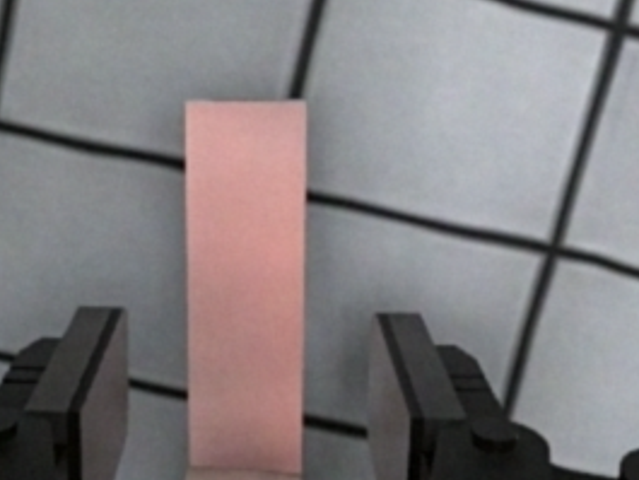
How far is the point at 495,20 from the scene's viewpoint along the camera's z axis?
0.16 m

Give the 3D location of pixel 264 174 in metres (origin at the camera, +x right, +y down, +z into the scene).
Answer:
(-0.009, -0.010, 0.161)

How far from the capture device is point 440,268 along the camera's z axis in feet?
0.56

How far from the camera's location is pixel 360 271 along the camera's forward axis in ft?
0.56

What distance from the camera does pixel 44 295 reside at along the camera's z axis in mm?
168

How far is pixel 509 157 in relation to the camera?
0.542 feet

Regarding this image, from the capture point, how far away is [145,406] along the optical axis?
0.17 metres

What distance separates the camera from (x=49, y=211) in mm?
164

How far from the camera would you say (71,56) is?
0.16 m

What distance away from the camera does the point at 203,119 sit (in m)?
0.16
